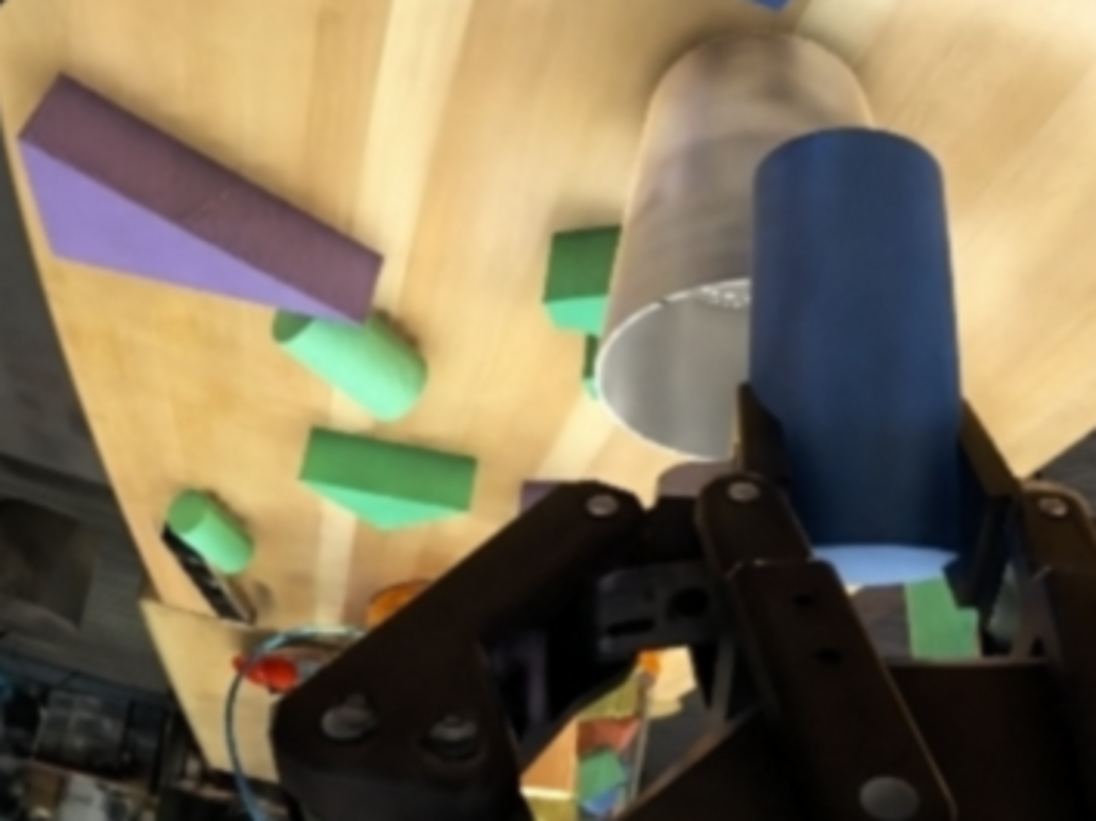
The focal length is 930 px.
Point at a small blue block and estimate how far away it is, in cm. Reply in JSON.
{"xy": [859, 491], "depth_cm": 13.7}
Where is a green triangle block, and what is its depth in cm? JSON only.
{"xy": [419, 487], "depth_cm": 53.3}
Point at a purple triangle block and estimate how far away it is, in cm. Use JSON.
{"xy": [85, 199], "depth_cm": 31.8}
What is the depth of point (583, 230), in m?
0.386
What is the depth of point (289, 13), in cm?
29.8
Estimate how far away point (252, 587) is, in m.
0.796
